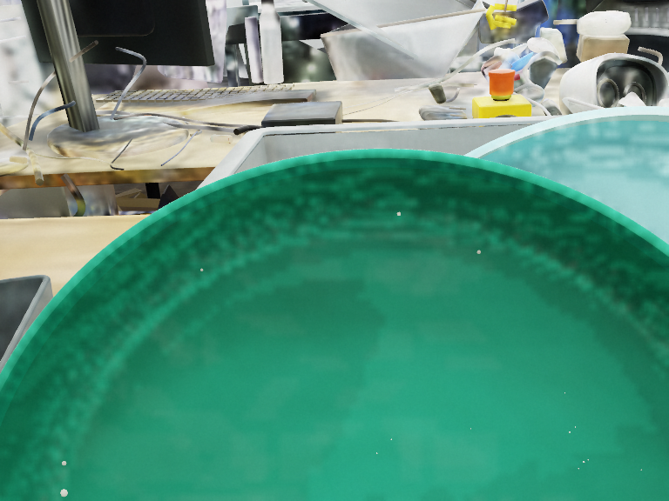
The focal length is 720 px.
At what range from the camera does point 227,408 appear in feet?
0.553

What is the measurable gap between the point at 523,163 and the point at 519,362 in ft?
0.181

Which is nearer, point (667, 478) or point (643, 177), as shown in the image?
point (667, 478)

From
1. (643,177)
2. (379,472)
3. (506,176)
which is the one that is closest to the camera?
(506,176)

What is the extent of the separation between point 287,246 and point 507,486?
0.073 metres

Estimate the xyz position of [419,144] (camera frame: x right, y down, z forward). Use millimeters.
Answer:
(72, -90, 617)

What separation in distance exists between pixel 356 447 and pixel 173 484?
0.044m

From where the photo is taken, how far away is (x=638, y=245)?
144mm

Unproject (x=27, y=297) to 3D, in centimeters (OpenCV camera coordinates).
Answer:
(-11.4, 1.7, 26.9)

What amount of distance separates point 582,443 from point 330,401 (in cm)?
5.7

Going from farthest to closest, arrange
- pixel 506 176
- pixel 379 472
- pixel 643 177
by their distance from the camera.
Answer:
1. pixel 643 177
2. pixel 379 472
3. pixel 506 176

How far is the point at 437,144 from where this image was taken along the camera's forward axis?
615 mm

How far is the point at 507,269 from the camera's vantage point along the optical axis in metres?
0.163

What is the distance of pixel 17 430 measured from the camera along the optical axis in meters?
0.163

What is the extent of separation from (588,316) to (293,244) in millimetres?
68

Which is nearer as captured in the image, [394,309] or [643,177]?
[394,309]

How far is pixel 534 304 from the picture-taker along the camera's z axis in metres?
0.162

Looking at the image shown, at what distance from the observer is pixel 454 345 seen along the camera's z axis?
16.3 cm

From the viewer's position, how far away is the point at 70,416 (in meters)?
0.172

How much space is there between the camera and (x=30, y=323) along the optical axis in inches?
9.31

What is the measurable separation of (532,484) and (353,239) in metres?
0.068

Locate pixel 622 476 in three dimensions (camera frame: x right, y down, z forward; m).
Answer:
(0.063, 0.050, 0.159)
